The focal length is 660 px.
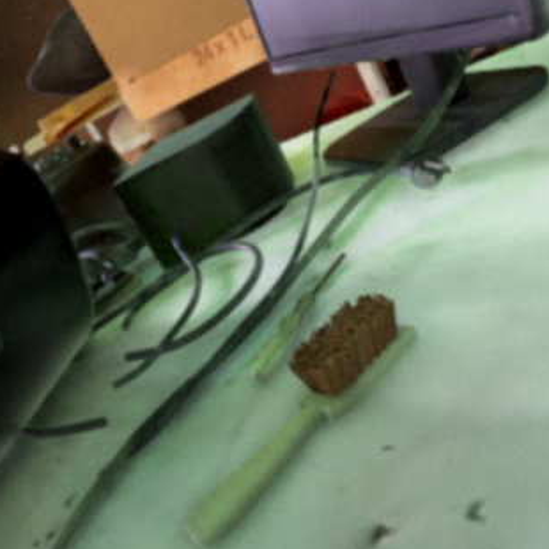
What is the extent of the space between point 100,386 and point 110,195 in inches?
16.10

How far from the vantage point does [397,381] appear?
1.027 feet

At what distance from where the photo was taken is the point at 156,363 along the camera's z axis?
463mm

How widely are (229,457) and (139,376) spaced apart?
15.7 cm

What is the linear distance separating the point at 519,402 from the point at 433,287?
4.75 inches

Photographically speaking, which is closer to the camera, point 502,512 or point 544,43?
point 502,512

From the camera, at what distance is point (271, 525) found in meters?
0.264

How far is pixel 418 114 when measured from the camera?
644mm

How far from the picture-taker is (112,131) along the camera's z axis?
175.0 cm

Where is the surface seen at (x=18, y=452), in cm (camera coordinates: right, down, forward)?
(-17.8, 12.4, 44.2)

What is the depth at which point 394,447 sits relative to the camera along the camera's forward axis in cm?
27.3

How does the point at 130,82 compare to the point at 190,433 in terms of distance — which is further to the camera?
the point at 130,82

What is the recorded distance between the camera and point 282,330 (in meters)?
0.390

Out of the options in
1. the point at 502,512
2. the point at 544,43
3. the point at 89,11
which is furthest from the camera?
the point at 89,11

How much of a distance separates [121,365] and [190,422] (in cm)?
14.0

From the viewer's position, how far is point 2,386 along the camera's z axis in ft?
1.376

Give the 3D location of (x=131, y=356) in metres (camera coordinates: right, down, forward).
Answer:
(-0.106, 0.062, 0.483)

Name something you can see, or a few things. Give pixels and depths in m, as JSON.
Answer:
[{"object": "brush", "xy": [339, 362], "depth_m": 0.304}]
